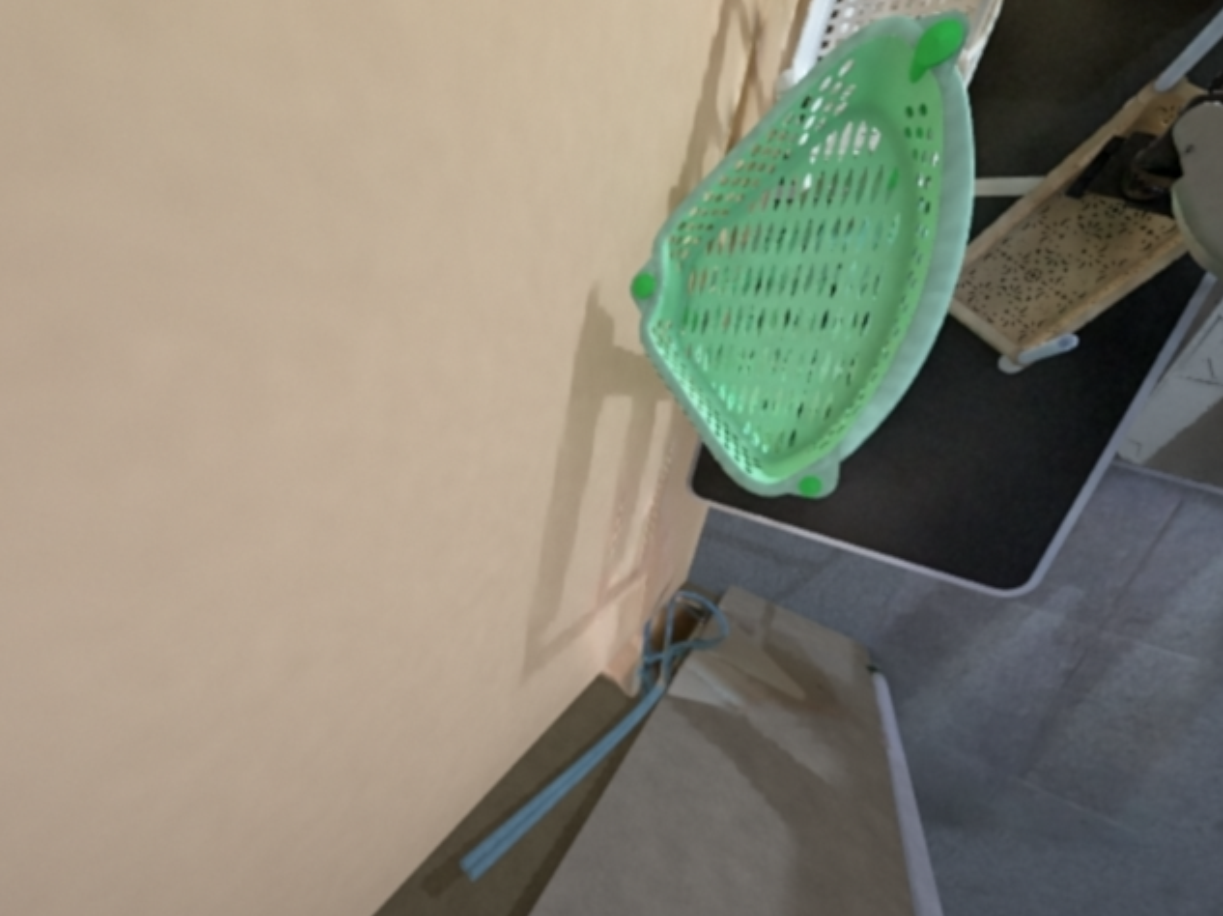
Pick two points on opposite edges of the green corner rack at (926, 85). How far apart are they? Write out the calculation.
Real size: about 25.4 cm
Opposite edges: (726, 155), (944, 316)
Size in pixels = sqrt((944 - 726)^2 + (316 - 155)^2) = 271 px
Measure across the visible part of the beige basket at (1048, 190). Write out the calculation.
Real size: about 19.6 cm
Opposite edges: (1051, 174), (1146, 279)
Size in pixels = sqrt((1146 - 1051)^2 + (279 - 174)^2) = 142 px
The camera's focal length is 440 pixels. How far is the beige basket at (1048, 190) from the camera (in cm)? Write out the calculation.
Distance = focal length * real size / size in pixels = 440 * 19.6 / 142 = 60.7 cm
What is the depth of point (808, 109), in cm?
41.4
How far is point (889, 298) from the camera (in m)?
0.438
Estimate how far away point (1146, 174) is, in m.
0.487
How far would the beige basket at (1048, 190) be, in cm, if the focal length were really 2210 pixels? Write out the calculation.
Distance = focal length * real size / size in pixels = 2210 * 19.6 / 142 = 305.0 cm
